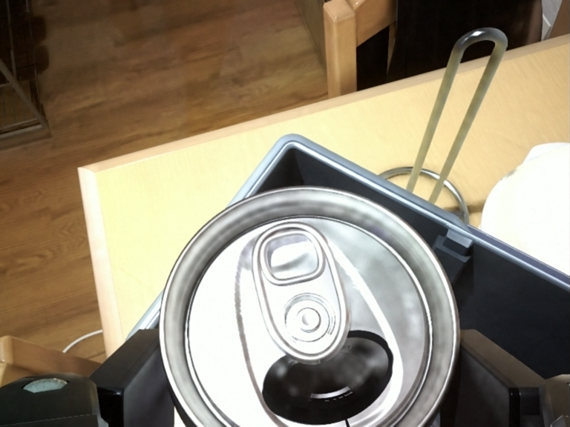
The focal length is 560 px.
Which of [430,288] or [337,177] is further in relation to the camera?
[337,177]

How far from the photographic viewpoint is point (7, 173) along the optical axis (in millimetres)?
1659

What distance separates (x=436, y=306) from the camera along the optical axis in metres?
0.105

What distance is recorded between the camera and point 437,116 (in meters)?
0.484

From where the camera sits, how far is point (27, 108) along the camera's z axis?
1.762 m

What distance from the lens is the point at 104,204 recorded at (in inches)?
27.87

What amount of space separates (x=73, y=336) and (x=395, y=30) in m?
1.098

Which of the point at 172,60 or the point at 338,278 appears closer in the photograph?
the point at 338,278

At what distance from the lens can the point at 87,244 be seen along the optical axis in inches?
60.84

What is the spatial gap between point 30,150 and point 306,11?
3.126ft

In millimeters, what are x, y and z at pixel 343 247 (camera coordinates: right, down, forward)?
(12, 7, 112)

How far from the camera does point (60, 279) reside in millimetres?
1504

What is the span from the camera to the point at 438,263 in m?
0.105

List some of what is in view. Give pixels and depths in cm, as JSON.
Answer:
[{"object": "metal paper towel holder", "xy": [448, 164], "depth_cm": 55.9}]

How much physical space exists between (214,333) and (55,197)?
164.5cm

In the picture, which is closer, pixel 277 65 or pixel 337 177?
pixel 337 177

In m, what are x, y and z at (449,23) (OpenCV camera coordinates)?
(0.238, -0.275, 0.817)

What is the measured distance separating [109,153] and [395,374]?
167.7 cm
